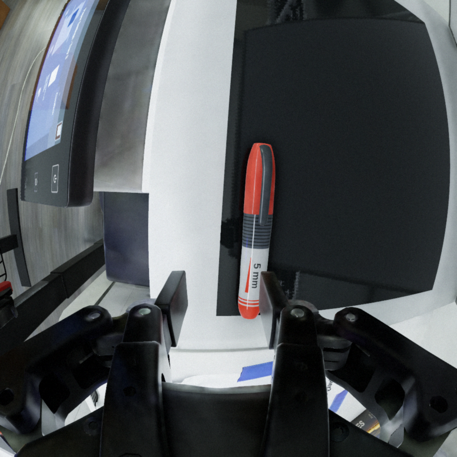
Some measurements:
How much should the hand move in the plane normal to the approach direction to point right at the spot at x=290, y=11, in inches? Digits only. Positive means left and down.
(-2.5, -9.1)

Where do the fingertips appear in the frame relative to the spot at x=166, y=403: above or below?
above

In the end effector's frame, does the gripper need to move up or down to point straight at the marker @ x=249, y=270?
down

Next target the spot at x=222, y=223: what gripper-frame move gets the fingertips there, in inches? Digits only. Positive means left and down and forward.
(0.1, -0.9, 2.4)

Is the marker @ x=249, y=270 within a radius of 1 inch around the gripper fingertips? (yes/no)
no

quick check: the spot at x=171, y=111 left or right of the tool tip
left

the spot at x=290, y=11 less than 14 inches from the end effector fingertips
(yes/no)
yes

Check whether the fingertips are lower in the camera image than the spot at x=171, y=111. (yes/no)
yes

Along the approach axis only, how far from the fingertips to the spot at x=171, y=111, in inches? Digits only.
2.4

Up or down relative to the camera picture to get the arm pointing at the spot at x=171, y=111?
up

